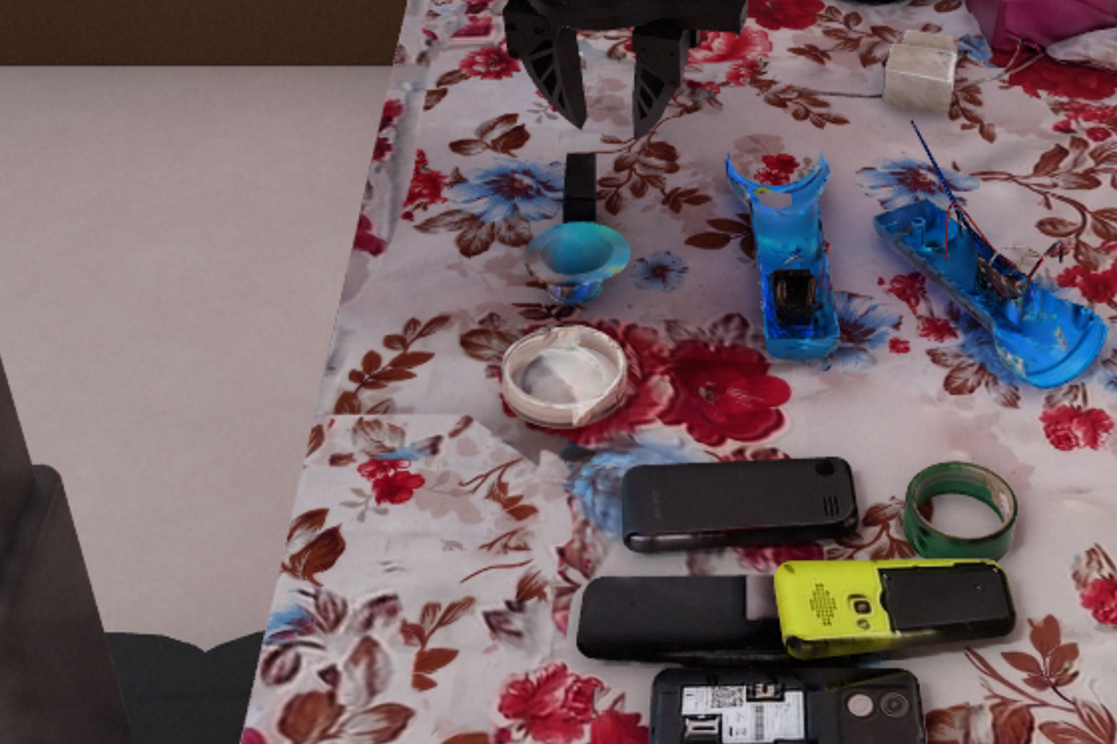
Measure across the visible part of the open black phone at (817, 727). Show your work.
Physical size: about 10.9 cm
Edges: (648, 727), (925, 727)
Size in pixels = 925 - 648 = 277 px
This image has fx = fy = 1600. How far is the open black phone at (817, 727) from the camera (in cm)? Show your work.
Distance from the camera = focal length * physical size / size in pixels = 1600 * 10.9 / 277 = 63.0 cm
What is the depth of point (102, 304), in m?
2.02
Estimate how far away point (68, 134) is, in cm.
232.3
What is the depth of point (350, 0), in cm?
245.2
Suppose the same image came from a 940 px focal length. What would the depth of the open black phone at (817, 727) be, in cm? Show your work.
Distance from the camera = focal length * physical size / size in pixels = 940 * 10.9 / 277 = 37.0 cm
